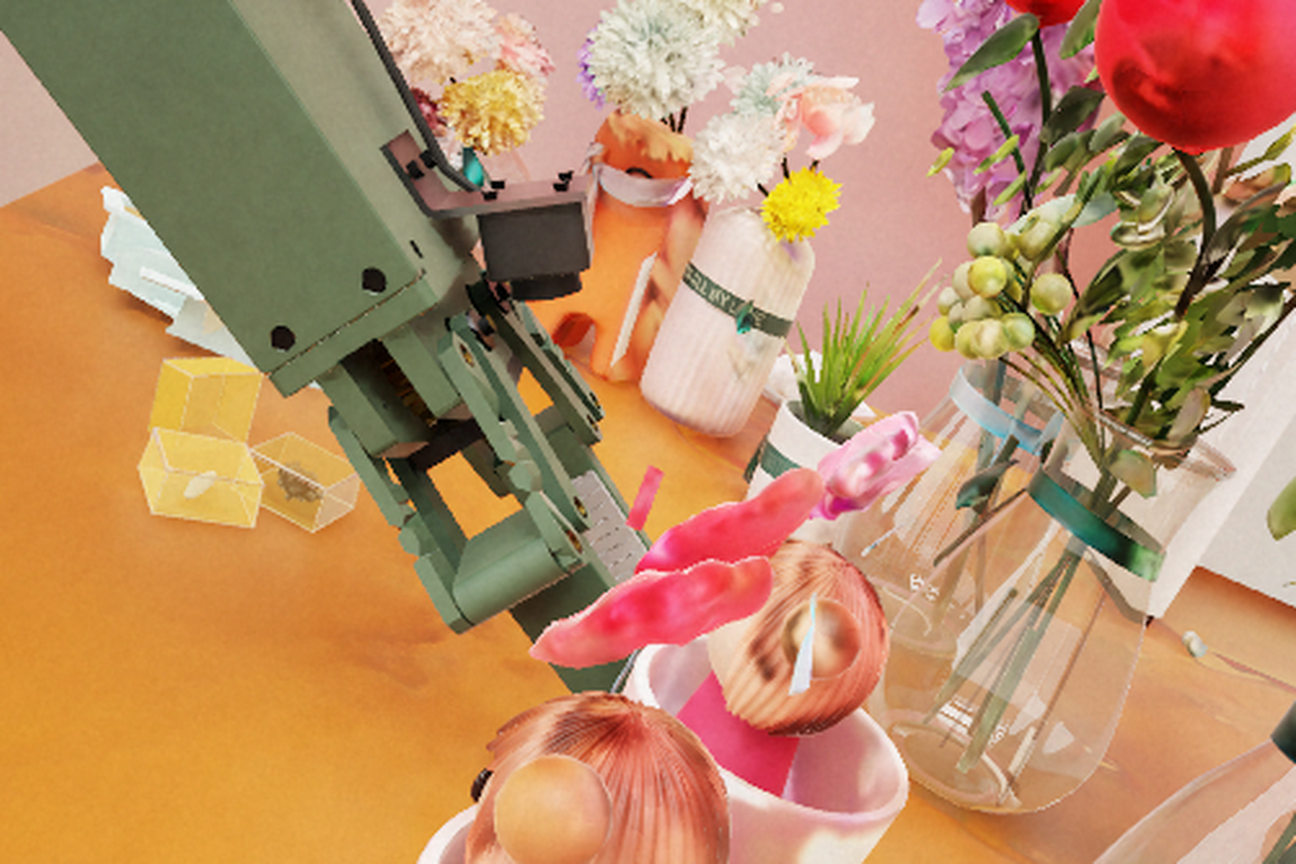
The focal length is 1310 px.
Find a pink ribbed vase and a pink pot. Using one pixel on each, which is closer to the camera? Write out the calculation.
Pink ribbed vase: pixel (725, 296), depth ≈ 66.6 cm
Pink pot: pixel (596, 826), depth ≈ 16.7 cm
Comparison: 16.7 < 66.6
Answer: pink pot
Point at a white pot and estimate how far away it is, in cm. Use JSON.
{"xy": [810, 420], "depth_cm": 61.5}
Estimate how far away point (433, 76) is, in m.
0.706
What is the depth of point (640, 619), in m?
0.173
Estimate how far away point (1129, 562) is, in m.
0.416
